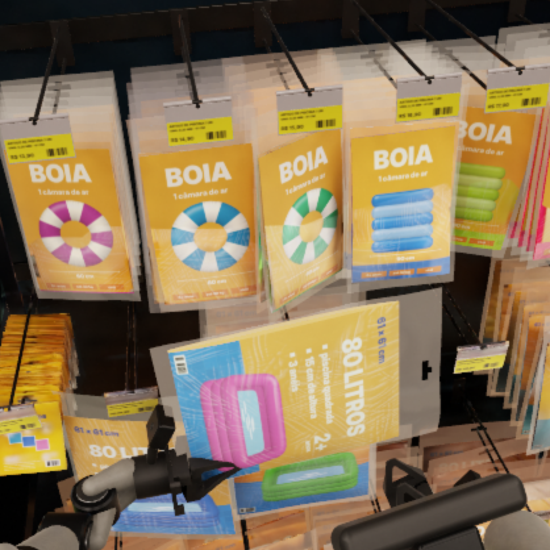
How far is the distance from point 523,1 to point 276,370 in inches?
31.80

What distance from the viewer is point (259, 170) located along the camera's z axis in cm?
103.7

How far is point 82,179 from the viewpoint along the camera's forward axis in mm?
1109

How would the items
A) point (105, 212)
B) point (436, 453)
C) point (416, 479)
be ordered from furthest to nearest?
point (436, 453), point (416, 479), point (105, 212)

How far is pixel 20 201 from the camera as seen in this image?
1.14 metres

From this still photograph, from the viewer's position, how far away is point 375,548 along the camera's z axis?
0.68 m

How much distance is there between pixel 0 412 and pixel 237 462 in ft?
1.23

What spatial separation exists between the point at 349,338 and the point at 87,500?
1.257 ft

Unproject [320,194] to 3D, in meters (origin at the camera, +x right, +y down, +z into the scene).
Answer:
(0.063, -0.113, 1.129)

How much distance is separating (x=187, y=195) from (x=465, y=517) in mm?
577

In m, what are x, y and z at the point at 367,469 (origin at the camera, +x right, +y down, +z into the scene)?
(0.165, 0.346, 1.435)

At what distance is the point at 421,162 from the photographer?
1.12m

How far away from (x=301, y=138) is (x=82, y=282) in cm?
40.3

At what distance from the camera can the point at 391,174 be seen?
111.6 cm

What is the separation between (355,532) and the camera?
67.9 centimetres

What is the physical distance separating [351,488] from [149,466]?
1.736 ft

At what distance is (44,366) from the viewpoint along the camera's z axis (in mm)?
1327

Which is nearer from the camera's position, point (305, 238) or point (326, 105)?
point (326, 105)

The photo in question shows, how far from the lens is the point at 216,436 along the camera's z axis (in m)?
1.02

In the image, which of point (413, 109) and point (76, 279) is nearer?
point (413, 109)

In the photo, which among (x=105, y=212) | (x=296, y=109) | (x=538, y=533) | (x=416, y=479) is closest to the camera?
(x=538, y=533)

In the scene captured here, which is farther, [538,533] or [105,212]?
[105,212]

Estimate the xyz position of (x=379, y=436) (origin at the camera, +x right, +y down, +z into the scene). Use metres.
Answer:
(0.143, 0.221, 1.104)
